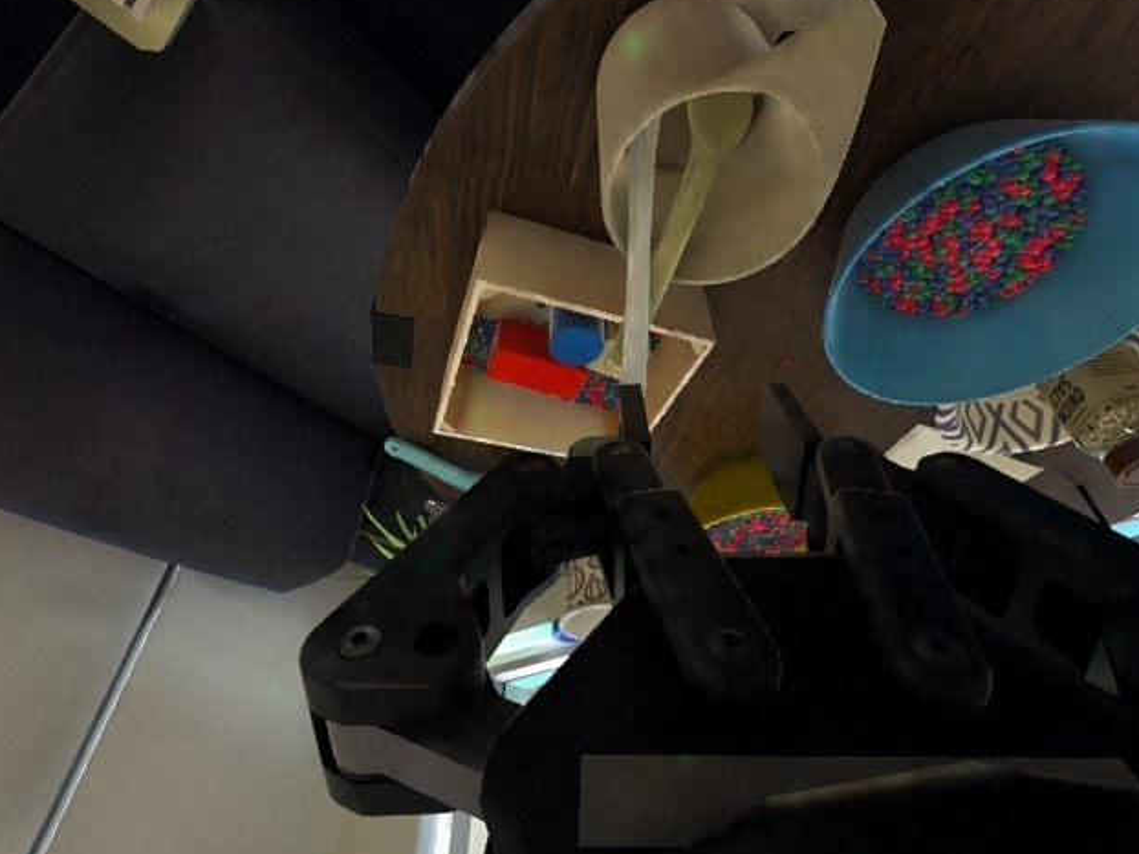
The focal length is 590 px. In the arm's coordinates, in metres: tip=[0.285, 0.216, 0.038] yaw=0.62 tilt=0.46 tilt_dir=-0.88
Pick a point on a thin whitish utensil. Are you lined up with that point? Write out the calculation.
Thin whitish utensil: at (638, 305)
Spot straight below the gripper: (671, 251)
Gap right in the picture ≈ -0.016 m
Gap up in the picture ≈ -0.001 m
Picture right, in the arm's axes = (cos(yaw), sin(yaw)) = (cos(0.62), sin(0.62)) = (0.814, 0.581)
Picture up, in the arm's axes = (-sin(yaw), cos(yaw)) = (-0.581, 0.814)
Move = gap right × picture right + gap up × picture up = -0.016 × (0.814, 0.581) + (-0.001) × (-0.581, 0.814) = (-0.012, -0.010) m
Goal = tip + move = (0.285, 0.216) + (-0.012, -0.010) = (0.273, 0.206) m
Length of the move = √((-0.012)² + (-0.010)²) = 0.016 m
Lined up (within 0.02 m)? 0.016 < 0.02, so yes
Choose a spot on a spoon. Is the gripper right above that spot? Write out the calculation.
Spoon: at (733, 110)
Spot straight below the gripper: (671, 251)
Gap right in the picture ≈ 0.034 m
Gap up in the picture ≈ 0.021 m
Picture right, in the arm's axes = (cos(yaw), sin(yaw)) = (cos(0.62), sin(0.62)) = (0.814, 0.581)
Picture up, in the arm's axes = (-sin(yaw), cos(yaw)) = (-0.581, 0.814)
Move = gap right × picture right + gap up × picture up = 0.034 × (0.814, 0.581) + 0.021 × (-0.581, 0.814) = (0.015, 0.037) m
Goal = tip + move = (0.285, 0.216) + (0.015, 0.037) = (0.300, 0.253) m
Length of the move = √(0.015² + 0.037²) = 0.040 m
Lined up (within 0.02 m)? 0.040 ≥ 0.02, so no
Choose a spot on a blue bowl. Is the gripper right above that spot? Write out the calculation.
Blue bowl: at (1132, 231)
Spot straight below the gripper: (671, 251)
Gap right in the picture ≈ 0.244 m
Gap up in the picture ≈ -0.034 m, ignoring height (the point only appears above the landing spot because of the viewpoint)
Picture right, in the arm's axes = (cos(yaw), sin(yaw)) = (cos(0.62), sin(0.62)) = (0.814, 0.581)
Picture up, in the arm's axes = (-sin(yaw), cos(yaw)) = (-0.581, 0.814)
Move = gap right × picture right + gap up × picture up = 0.244 × (0.814, 0.581) + (-0.034) × (-0.581, 0.814) = (0.218, 0.114) m
Goal = tip + move = (0.285, 0.216) + (0.218, 0.114) = (0.503, 0.330) m
Length of the move = √(0.218² + 0.114²) = 0.246 m
Lined up (within 0.02 m)? 0.246 ≥ 0.02, so no
